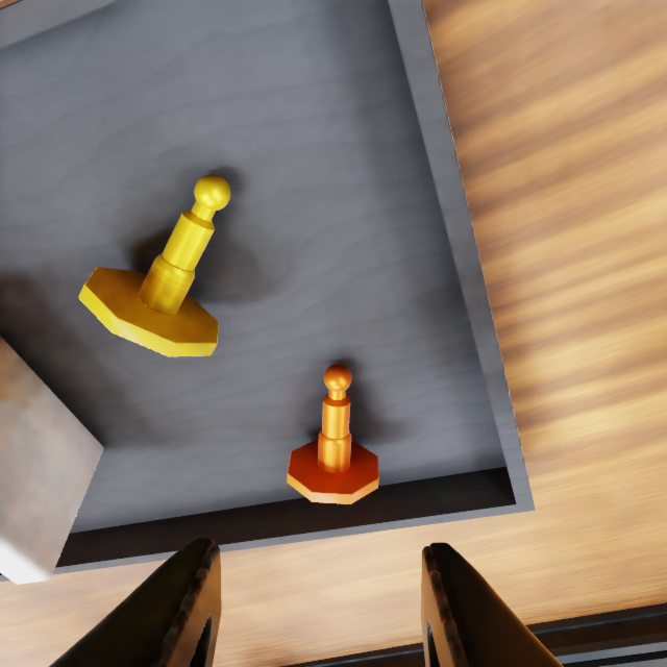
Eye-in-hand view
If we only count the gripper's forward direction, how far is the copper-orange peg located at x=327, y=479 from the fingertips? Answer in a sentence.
I'd say 4cm.

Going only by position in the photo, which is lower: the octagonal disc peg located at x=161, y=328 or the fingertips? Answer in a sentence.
The fingertips are lower in the photo.

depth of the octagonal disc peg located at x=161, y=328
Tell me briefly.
Around 10cm.

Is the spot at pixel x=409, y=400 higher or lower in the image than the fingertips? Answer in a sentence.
The spot at pixel x=409, y=400 is higher in the image.

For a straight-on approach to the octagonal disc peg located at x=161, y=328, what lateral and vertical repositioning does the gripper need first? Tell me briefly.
3cm left and 3cm up.

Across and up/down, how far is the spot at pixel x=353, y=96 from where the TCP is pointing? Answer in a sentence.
Slide 1cm right and 7cm up.

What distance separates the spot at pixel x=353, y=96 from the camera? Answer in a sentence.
The depth is 9cm.

